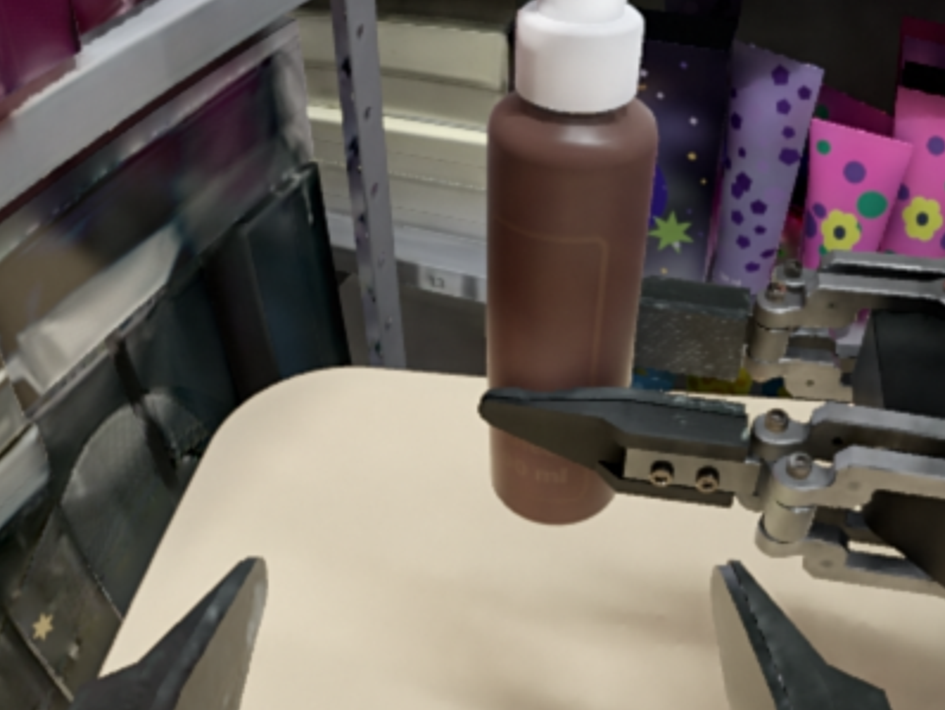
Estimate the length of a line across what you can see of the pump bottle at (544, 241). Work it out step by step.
True size ≈ 3.3 cm
Edge pixels: (487, 241), (645, 241)
Size in pixels = 645 − 487 = 158 px
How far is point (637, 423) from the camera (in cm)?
19.4
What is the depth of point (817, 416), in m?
0.185
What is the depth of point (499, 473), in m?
0.232
